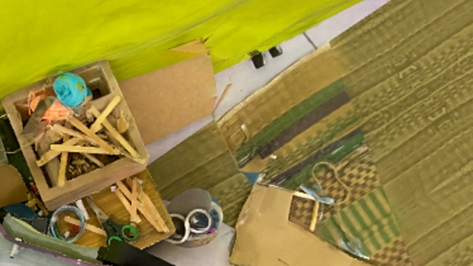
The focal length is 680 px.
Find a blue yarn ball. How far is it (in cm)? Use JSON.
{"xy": [76, 86], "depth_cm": 109.6}
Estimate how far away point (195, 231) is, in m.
1.348
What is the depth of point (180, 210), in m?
1.365
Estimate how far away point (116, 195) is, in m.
1.219
